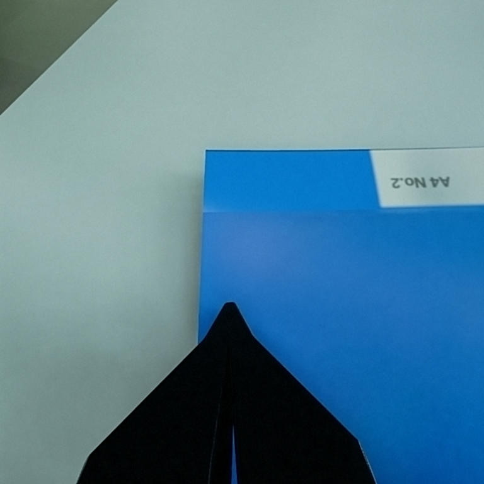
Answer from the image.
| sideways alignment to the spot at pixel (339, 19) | Right: 10.6 centimeters. |
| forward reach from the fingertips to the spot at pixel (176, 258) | 5.0 centimeters. |
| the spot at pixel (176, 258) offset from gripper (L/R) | Left: 3.2 centimeters. |
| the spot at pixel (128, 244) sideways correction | Left: 6.2 centimeters. |
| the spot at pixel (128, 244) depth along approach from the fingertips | 5.7 centimeters. |
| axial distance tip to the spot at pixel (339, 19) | 22.4 centimeters. |
